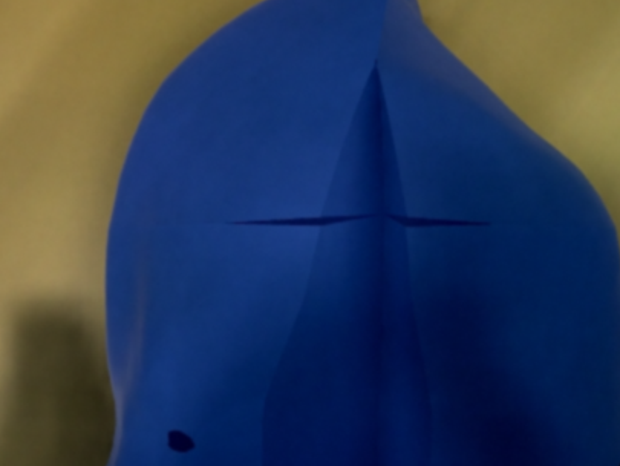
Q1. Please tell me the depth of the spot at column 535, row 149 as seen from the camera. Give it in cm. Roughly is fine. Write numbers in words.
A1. nine centimetres

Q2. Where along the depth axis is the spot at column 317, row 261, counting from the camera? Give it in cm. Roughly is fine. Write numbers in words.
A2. eight centimetres

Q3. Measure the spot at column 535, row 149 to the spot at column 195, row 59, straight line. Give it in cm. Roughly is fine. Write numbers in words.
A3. four centimetres

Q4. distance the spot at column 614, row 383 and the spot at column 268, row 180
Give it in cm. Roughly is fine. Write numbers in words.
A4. four centimetres

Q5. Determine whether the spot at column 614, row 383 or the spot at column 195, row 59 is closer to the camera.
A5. the spot at column 614, row 383

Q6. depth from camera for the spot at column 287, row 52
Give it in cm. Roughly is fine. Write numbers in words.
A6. nine centimetres

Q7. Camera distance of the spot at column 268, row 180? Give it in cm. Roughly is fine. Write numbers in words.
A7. eight centimetres

